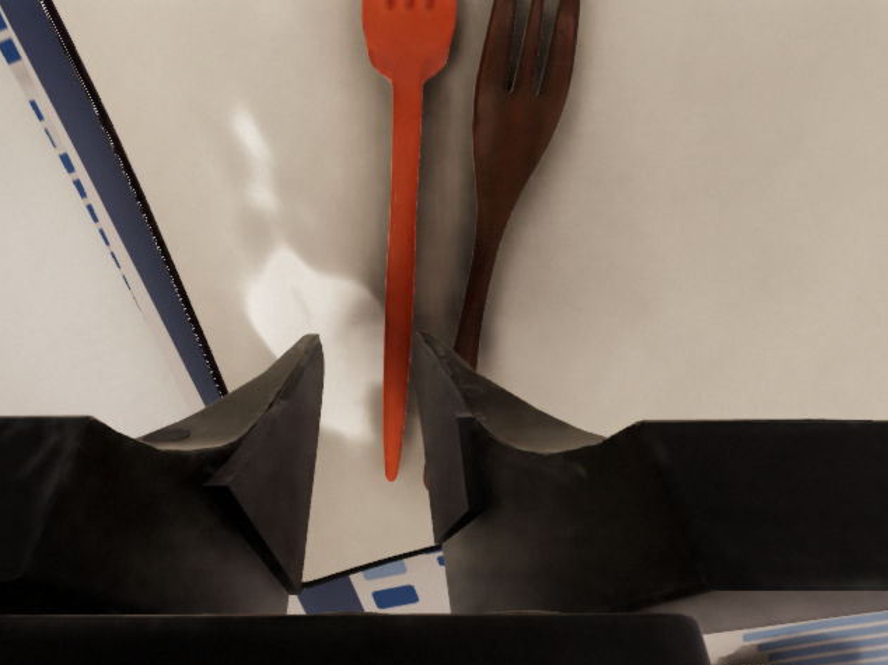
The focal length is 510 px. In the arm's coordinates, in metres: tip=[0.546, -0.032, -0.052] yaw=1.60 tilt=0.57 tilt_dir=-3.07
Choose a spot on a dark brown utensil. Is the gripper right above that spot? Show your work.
Dark brown utensil: at (499, 179)
Going straight down, the gripper lands at: (371, 303)
Gap right in the picture ≈ 0.035 m
Gap up in the picture ≈ 0.038 m
Picture right, in the arm's axes = (cos(yaw), sin(yaw)) = (cos(1.60), sin(1.60)) = (-0.029, 1.000)
Picture up, in the arm's axes = (-sin(yaw), cos(yaw)) = (-1.000, -0.029)
Move = gap right * picture right + gap up * picture up = 0.035 * (-0.029, 1.000) + 0.038 * (-1.000, -0.029) = (-0.039, 0.034) m
New position = tip + move = (0.546, -0.032) + (-0.039, 0.034) = (0.507, 0.002) m
Distance to move = sqrt((-0.039)^2 + 0.034^2) = 0.052 m
Lined up (within 0.02 m)? 0.052 >= 0.02, so no
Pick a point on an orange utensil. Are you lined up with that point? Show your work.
Orange utensil: at (397, 48)
Going straight down, the gripper lands at: (371, 303)
Gap right in the picture ≈ 0.008 m
Gap up in the picture ≈ 0.070 m
Picture right, in the arm's axes = (cos(yaw), sin(yaw)) = (cos(1.60), sin(1.60)) = (-0.029, 1.000)
Picture up, in the arm's axes = (-sin(yaw), cos(yaw)) = (-1.000, -0.029)
Move = gap right * picture right + gap up * picture up = 0.008 * (-0.029, 1.000) + 0.070 * (-1.000, -0.029) = (-0.070, 0.006) m
New position = tip + move = (0.546, -0.032) + (-0.070, 0.006) = (0.476, -0.026) m
Distance to move = sqrt((-0.070)^2 + 0.006^2) = 0.070 m
Lined up (within 0.02 m)? 0.070 >= 0.02, so no
